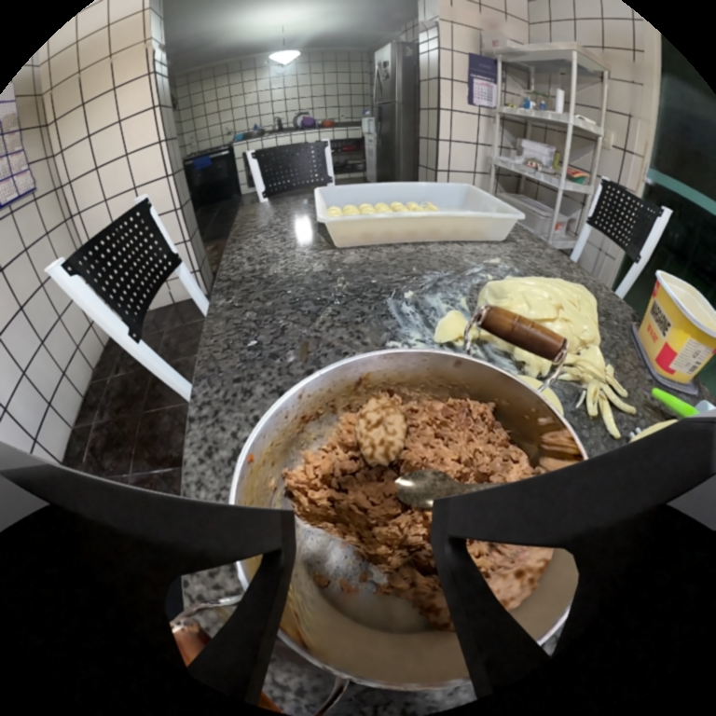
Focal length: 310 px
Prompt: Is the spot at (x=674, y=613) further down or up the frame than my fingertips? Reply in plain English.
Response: In the frame, the spot at (x=674, y=613) appears further down.

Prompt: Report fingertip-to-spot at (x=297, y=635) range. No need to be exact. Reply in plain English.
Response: 3 inches, roughly.

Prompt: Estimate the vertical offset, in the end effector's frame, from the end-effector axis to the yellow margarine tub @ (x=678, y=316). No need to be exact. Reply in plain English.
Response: Go 5 inches up.

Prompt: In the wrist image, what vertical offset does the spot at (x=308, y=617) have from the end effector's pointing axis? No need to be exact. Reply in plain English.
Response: Jog 3 inches down.

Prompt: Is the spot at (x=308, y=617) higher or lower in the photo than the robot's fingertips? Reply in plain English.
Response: In the photo, the spot at (x=308, y=617) appears lower than the robot's fingertips.

